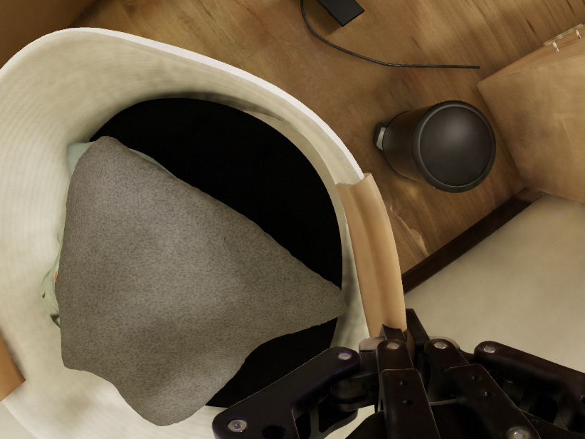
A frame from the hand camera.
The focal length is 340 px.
How far forward is the gray towel at pixel x=159, y=323, measured from the fingertips along where the gripper points? Round it. 0.07 metres
Do you need to move left to be aligned with the gray towel at pixel x=159, y=323? Yes
